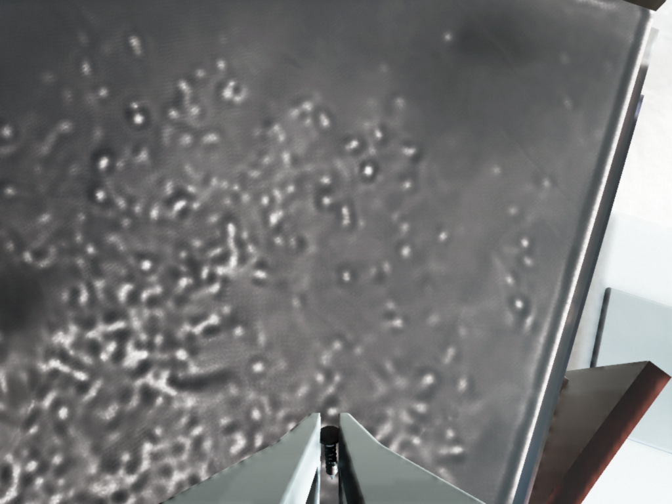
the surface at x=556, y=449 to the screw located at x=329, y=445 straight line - 264mm
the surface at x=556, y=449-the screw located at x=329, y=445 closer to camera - the screw located at x=329, y=445
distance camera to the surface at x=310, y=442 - 84mm
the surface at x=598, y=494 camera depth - 568mm
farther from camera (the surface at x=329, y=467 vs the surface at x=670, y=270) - the surface at x=670, y=270
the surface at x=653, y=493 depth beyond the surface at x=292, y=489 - 507mm
